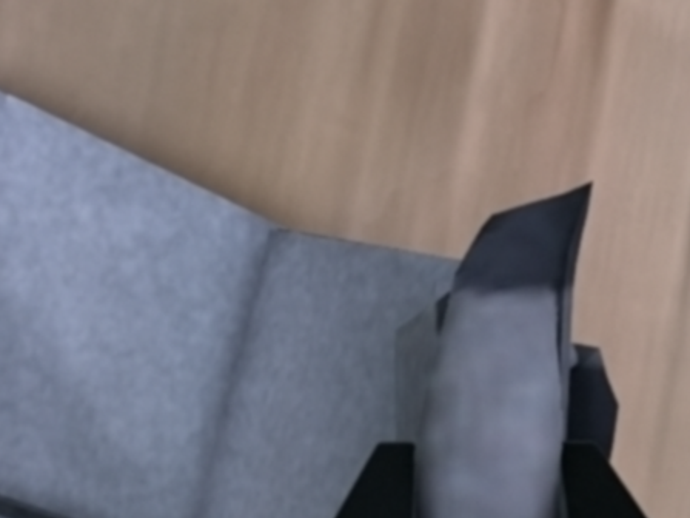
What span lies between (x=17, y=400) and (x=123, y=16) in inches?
3.55

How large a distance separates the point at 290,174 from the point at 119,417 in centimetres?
7.5

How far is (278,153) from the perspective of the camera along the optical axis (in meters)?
0.364

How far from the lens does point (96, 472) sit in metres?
0.326

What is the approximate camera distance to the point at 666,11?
43.7 cm

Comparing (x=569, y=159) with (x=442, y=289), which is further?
(x=569, y=159)

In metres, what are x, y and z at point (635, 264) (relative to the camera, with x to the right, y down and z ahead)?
(0.084, 0.002, 0.428)

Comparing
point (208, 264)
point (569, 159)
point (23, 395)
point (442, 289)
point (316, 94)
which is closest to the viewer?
point (442, 289)

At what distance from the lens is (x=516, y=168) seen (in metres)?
0.405

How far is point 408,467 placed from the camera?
0.133 m

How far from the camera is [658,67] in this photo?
0.435 meters

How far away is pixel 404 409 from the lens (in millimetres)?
210

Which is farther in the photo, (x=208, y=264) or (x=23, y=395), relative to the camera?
(x=208, y=264)

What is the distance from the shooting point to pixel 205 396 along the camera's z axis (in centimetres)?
33.9

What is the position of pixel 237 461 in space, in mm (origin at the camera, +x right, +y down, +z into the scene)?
(-24, 45, 333)

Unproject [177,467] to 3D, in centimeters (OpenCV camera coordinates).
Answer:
(-3.7, 4.6, 33.6)

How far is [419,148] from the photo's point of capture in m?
0.387

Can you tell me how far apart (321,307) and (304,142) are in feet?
0.185

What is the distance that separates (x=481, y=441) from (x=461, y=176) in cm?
27.0

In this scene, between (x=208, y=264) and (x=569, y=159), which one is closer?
(x=208, y=264)

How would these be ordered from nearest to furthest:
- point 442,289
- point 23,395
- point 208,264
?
point 442,289 → point 23,395 → point 208,264

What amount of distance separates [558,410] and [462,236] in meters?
0.261

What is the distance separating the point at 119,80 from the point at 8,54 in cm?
2.6
